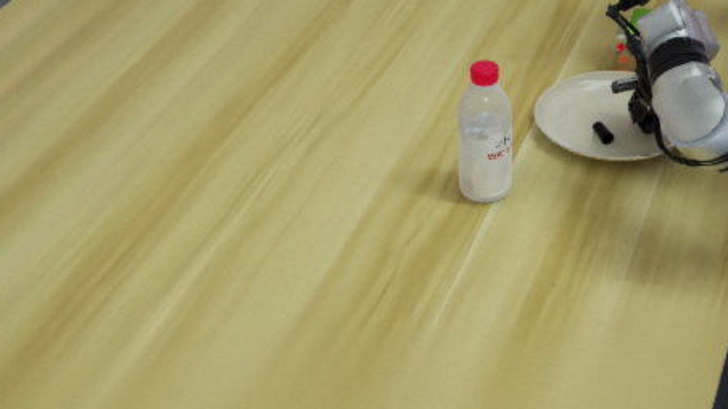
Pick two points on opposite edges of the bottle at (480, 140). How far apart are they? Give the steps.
Physical span: about 5.9 cm
Opposite edges: (459, 140), (512, 140)
Span in the image = 512 - 459 = 53 px
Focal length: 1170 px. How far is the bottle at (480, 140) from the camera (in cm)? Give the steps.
Distance = focal length * physical span / span in the image = 1170 * 5.9 / 53 = 130.2 cm
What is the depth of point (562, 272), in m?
1.250
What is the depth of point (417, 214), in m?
1.359
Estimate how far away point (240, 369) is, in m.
1.191
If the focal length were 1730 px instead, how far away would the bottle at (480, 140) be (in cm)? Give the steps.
Distance = focal length * physical span / span in the image = 1730 * 5.9 / 53 = 192.6 cm
